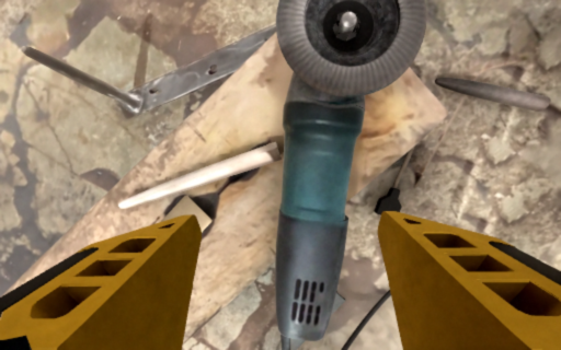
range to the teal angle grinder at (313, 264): 17.9 centimetres
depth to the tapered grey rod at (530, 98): 32.5 centimetres
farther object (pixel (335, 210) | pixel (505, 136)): pixel (505, 136)
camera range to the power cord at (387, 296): 36.1 centimetres
